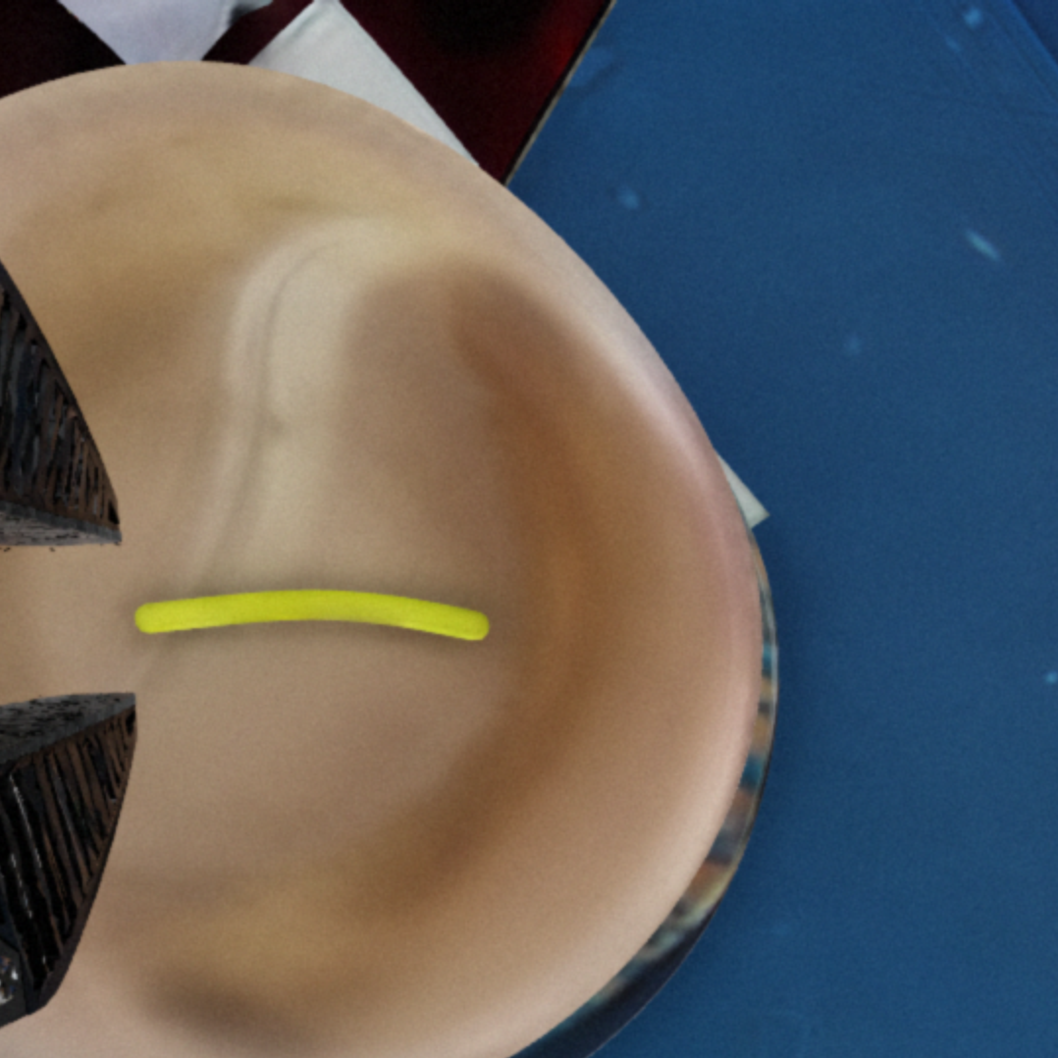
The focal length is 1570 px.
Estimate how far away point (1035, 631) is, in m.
0.381
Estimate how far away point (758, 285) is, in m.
0.358
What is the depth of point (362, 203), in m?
0.281
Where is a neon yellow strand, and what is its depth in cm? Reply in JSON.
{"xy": [201, 613], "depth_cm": 33.0}
